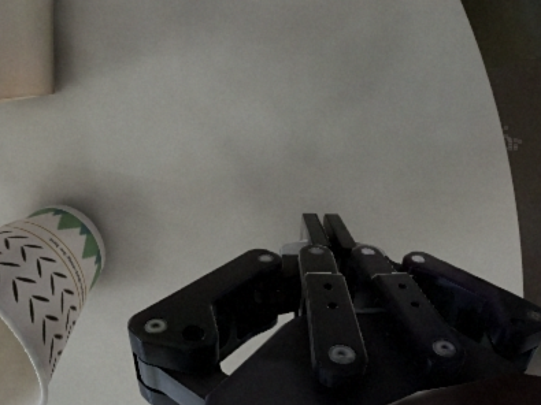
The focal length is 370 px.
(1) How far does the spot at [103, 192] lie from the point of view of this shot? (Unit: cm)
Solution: 20.5 cm
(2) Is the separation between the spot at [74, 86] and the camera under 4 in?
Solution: No
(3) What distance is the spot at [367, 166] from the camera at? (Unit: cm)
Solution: 20.8 cm
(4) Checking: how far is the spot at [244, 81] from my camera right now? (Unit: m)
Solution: 0.190 m
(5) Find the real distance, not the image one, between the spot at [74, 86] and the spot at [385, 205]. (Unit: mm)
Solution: 197 mm
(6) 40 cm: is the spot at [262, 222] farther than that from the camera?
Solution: No
